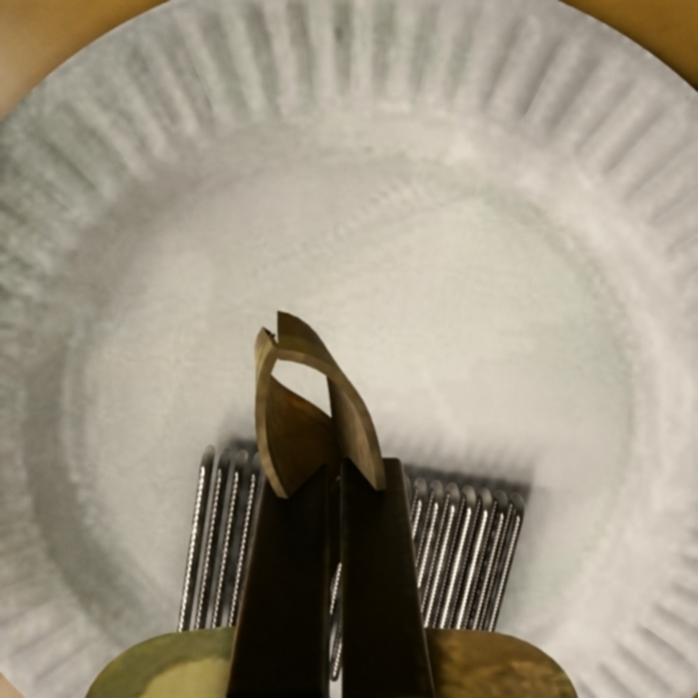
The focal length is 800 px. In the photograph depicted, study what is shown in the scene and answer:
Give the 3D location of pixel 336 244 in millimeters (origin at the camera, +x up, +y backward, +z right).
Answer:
(25, -194, -3)

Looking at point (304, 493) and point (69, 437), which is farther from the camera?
point (69, 437)

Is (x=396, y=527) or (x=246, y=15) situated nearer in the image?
(x=396, y=527)

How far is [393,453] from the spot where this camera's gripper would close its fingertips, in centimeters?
11.3

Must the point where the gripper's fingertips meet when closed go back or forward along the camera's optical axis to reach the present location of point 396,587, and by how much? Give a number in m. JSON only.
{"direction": "back", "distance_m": 0.026}

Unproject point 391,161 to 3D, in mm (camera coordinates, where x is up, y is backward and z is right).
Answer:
(44, -188, 10)

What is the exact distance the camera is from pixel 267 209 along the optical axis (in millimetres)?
191

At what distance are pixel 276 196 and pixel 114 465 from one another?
0.272ft

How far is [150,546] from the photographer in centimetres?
21.7

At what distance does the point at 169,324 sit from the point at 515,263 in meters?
0.087

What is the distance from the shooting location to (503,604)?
22.3 centimetres

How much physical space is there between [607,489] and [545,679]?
157mm

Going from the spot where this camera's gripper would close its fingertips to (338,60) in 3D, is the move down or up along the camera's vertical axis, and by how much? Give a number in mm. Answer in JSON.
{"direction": "up", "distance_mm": 83}

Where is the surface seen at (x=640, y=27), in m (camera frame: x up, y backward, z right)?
(0.073, -0.180, 0.066)

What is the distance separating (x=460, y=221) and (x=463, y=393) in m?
0.044

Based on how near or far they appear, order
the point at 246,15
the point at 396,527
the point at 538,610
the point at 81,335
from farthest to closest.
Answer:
the point at 538,610
the point at 81,335
the point at 246,15
the point at 396,527

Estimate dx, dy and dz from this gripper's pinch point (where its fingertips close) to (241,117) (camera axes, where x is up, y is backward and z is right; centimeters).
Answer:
(7.3, -7.8, -2.2)

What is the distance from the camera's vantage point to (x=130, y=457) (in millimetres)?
210

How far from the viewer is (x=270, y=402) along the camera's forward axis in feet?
0.283

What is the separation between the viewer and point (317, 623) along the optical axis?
0.221 ft

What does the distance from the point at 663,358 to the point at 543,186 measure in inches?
2.09

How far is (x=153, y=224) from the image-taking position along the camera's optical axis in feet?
0.624

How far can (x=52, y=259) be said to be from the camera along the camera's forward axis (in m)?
0.185

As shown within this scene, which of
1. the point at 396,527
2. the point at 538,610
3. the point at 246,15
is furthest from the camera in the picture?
the point at 538,610

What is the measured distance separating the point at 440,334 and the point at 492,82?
61 millimetres

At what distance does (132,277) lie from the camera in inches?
7.70

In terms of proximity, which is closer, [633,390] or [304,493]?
[304,493]
